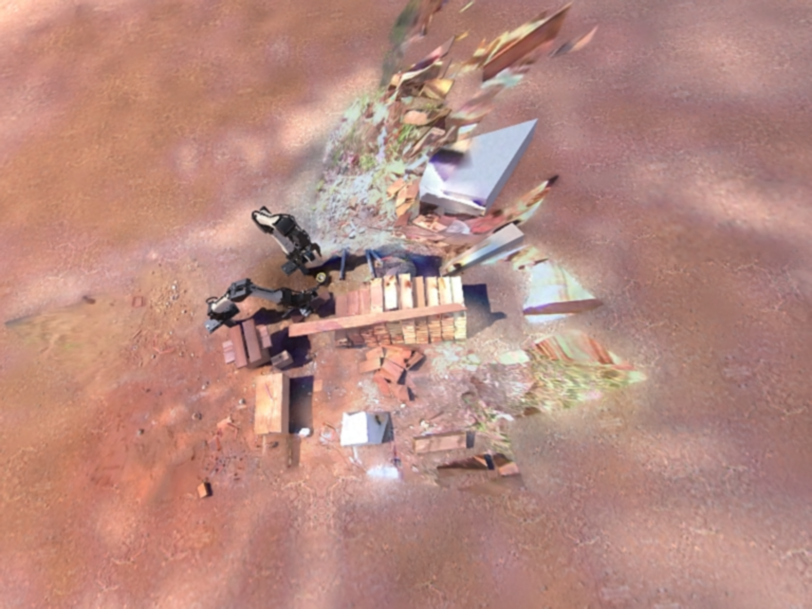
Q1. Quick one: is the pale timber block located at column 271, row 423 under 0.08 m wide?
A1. No

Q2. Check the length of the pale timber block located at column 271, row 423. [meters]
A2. 0.32

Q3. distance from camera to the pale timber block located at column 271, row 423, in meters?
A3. 2.01

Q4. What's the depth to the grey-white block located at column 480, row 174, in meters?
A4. 2.40

